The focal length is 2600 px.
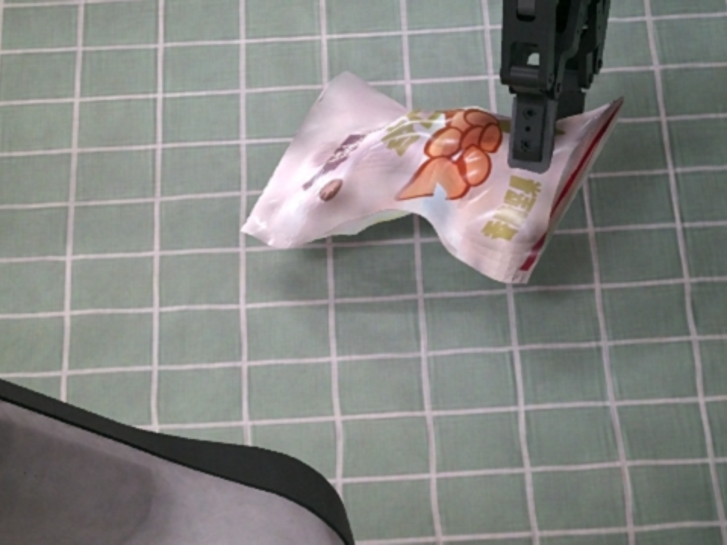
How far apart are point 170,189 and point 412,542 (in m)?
0.27

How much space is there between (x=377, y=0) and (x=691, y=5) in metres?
0.18

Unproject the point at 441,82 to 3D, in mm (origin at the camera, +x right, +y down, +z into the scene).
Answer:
(45, -109, 1485)

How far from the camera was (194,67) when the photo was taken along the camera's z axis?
150.4cm

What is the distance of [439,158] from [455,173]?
0.01 meters

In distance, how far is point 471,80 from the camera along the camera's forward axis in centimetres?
148.5

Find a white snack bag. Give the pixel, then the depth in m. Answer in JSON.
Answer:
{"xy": [330, 177], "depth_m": 1.347}

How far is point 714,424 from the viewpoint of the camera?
4.349 ft

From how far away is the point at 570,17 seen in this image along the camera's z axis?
1.31 m

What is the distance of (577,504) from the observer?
1.30m

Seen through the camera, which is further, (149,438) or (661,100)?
(661,100)

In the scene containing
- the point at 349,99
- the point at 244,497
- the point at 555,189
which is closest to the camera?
the point at 244,497

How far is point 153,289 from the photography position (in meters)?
1.40

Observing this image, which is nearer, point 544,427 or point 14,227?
point 544,427

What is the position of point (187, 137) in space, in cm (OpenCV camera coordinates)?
(-10.0, -7.7, 147.0)

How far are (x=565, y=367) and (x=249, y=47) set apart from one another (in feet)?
0.97

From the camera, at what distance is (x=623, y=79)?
147.8cm

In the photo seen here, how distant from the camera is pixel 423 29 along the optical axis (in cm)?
151.2
